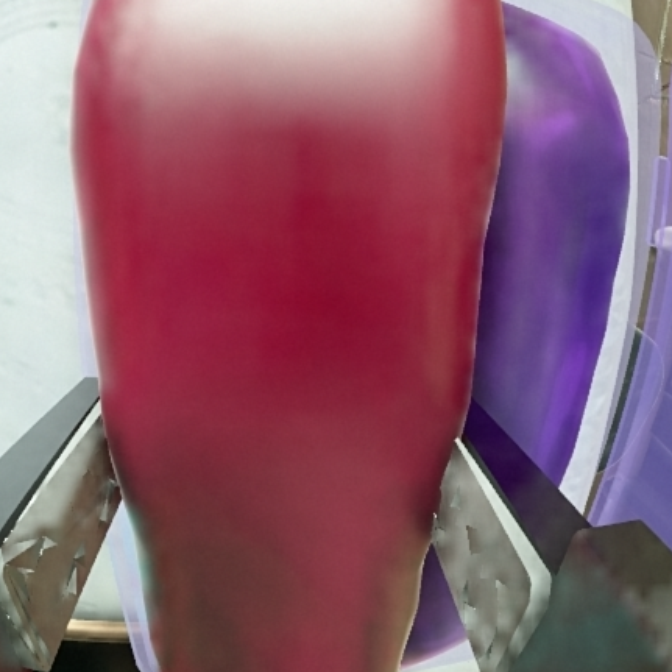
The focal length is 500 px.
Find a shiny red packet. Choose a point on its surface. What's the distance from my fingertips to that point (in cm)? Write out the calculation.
Where the fingertips would meet: pixel (270, 435), depth ≈ 7.2 cm
Shiny red packet: pixel (329, 354), depth ≈ 5.0 cm
Ahead = object depth - fingertip depth = 5.0 - 7.2 = -2.2 cm
Right of the fingertips ≈ 0.7 cm
Down from the fingertips ≈ -1.2 cm
Straight-line distance = √(ahead² + right² + down²) = √((-2.2)² + 0.7² + (-1.2)²) = 2.6 cm
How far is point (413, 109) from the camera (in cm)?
4.1
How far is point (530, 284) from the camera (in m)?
0.08
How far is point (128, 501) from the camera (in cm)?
6.1
